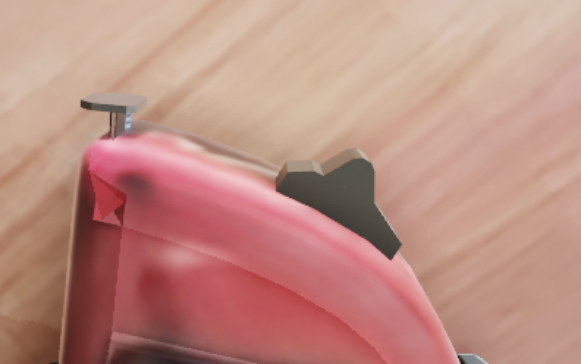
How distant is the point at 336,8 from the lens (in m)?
0.13

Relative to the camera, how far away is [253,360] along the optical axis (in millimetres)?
93

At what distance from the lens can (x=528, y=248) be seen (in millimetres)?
135

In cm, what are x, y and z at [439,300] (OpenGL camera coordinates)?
(2.7, -2.1, -13.7)

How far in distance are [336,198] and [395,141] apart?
0.111ft

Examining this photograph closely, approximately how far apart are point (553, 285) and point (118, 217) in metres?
0.08

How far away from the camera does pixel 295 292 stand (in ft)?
0.30

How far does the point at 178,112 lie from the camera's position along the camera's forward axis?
0.13 m

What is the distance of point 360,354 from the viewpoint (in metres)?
0.09

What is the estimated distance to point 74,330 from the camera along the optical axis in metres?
0.09

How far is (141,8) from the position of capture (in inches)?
4.94

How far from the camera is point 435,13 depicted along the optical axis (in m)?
0.13

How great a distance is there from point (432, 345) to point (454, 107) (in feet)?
0.16

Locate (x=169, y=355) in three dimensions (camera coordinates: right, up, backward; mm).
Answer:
(-15, -21, -90)

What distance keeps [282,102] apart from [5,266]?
2.30 inches

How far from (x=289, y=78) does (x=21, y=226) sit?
0.180 ft

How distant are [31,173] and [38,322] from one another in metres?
0.03

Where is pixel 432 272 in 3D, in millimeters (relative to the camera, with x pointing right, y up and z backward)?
(25, -16, -135)
